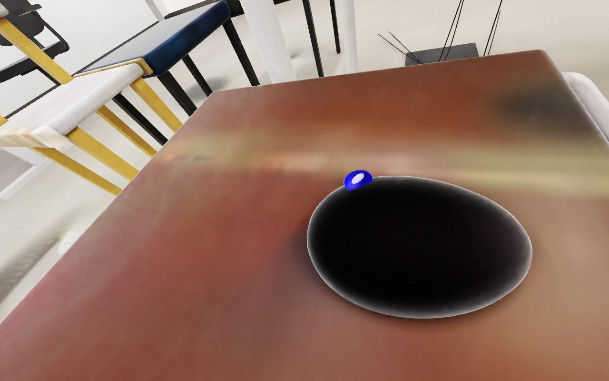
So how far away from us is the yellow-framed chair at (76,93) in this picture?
It's 55.3 centimeters away.
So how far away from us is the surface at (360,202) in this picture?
About 10.0 centimeters from the camera.
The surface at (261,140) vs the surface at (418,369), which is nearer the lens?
The closer one is the surface at (418,369).
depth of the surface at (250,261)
Roughly 13.3 centimeters.
